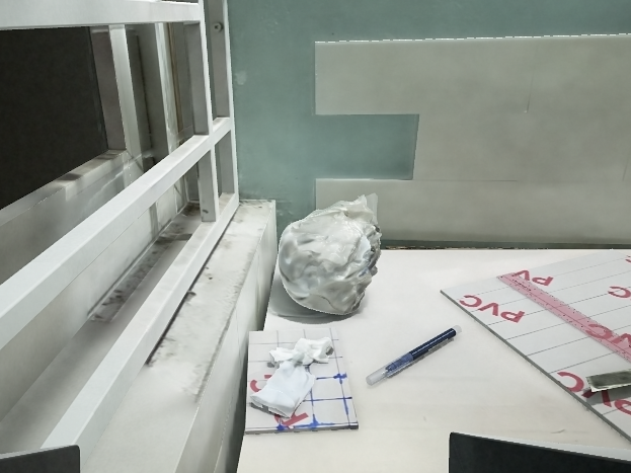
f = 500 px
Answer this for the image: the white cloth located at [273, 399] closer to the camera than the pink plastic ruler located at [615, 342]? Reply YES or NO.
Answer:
YES.
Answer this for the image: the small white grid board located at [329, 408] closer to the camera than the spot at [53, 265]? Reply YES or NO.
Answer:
NO.
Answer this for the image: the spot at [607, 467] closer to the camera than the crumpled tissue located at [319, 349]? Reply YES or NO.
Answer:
YES.
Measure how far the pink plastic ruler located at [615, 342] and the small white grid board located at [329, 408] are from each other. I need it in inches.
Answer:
Around 12.7 inches.
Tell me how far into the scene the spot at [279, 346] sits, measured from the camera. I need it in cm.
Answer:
Around 54.7 centimetres.
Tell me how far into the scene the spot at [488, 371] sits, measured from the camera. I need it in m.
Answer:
Around 0.517 metres.
